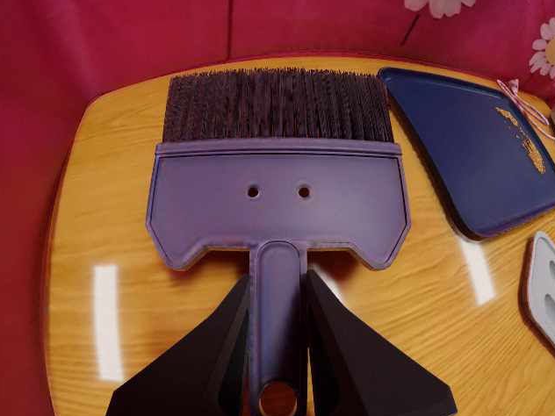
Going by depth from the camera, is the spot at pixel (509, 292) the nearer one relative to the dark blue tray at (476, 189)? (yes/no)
Yes.
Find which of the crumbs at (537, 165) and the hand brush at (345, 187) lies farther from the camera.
The crumbs.
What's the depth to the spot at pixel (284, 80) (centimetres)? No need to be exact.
15 cm.
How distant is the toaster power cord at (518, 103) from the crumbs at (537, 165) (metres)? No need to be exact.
0.18 m.
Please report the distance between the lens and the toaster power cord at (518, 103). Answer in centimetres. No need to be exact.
27 cm.
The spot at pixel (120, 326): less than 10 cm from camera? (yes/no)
No.
